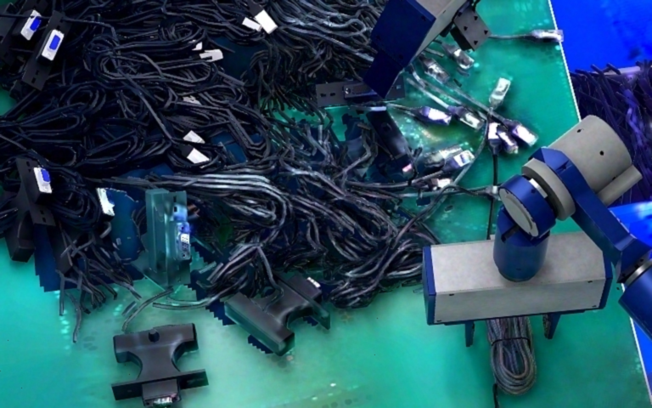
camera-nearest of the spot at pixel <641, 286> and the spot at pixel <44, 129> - The spot at pixel <641, 286>.
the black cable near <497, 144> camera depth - 239 centimetres.
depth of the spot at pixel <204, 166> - 230 centimetres.
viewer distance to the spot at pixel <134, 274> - 231 centimetres.
